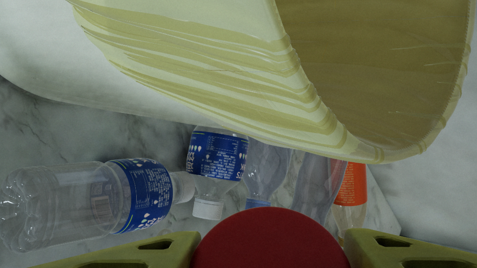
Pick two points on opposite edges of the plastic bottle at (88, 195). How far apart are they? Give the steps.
Physical size ≈ 6.2 cm
Opposite edges: (82, 162), (96, 239)
Size in the image = √((96 - 82)² + (239 - 162)²) = 78 px
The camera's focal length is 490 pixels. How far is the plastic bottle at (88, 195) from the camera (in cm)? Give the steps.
Distance from the camera = focal length × physical size / size in the image = 490 × 6.2 / 78 = 38.9 cm
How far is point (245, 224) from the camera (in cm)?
8.9
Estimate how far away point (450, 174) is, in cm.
79.4
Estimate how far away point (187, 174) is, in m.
0.486
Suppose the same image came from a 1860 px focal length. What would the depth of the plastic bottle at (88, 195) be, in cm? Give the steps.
Distance from the camera = focal length × physical size / size in the image = 1860 × 6.2 / 78 = 147.8 cm
